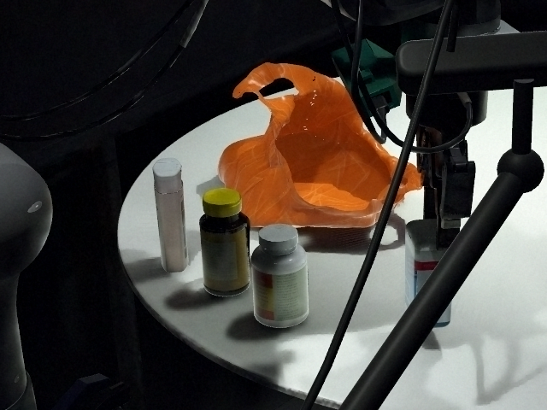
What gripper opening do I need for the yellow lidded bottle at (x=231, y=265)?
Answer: roughly 0.05m
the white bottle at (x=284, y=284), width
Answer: roughly 0.05m
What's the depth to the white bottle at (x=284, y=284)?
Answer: roughly 1.55m
